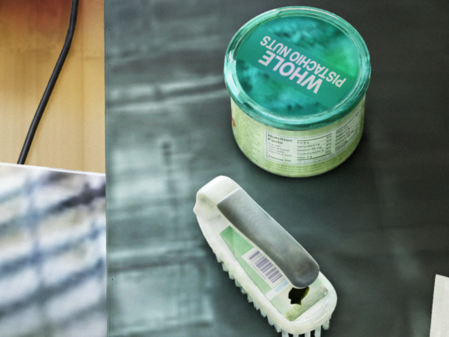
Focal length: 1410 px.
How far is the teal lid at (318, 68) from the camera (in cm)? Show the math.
Real size ≈ 8.8 cm
Edge pixels: (224, 68), (370, 68)
Size in pixels = 370 - 224 = 146 px
Distance from the camera = focal length · real size / size in pixels = 1410 · 8.8 / 146 = 85.0 cm
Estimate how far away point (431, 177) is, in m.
0.877
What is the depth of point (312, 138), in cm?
84.4
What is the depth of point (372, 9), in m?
0.948
